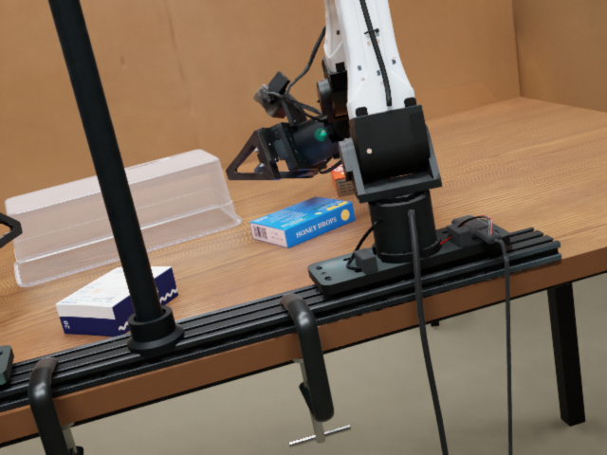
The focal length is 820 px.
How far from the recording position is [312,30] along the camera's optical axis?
1.52 meters

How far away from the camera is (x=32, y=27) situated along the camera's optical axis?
4.600 feet

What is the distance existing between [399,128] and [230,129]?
0.78 metres

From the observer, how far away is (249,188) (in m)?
1.36

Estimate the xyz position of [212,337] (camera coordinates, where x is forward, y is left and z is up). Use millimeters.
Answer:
(767, 85, -104)

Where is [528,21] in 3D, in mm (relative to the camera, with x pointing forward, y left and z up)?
(1567, -431, 395)

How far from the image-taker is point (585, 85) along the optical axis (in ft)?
4.72

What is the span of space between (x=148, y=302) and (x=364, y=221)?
0.40 m

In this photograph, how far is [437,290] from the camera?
0.81 metres

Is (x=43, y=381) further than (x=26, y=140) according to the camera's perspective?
No

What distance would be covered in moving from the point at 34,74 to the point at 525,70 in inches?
36.59

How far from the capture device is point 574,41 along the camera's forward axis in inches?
56.63

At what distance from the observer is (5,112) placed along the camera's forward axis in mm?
1427

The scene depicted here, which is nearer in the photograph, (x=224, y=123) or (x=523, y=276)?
(x=523, y=276)

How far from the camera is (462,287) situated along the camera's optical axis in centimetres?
81.5

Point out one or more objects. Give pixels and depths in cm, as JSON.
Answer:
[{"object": "small blue box", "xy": [304, 216], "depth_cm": 105.7}]

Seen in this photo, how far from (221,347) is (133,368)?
84mm

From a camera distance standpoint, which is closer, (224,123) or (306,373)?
(306,373)
